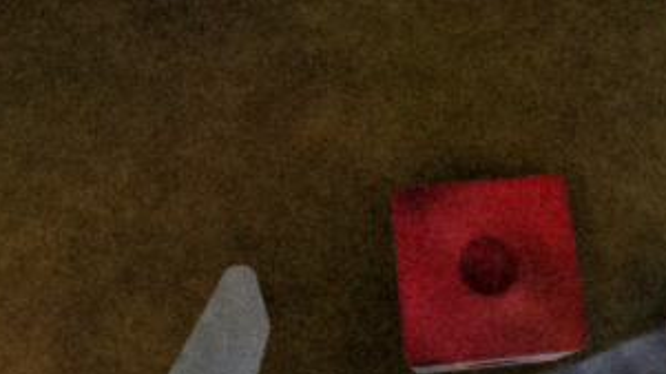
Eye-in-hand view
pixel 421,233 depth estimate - 129 mm
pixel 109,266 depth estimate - 173 mm
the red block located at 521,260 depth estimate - 124 mm
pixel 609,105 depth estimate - 166 mm
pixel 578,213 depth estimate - 159 mm
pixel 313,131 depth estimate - 176 mm
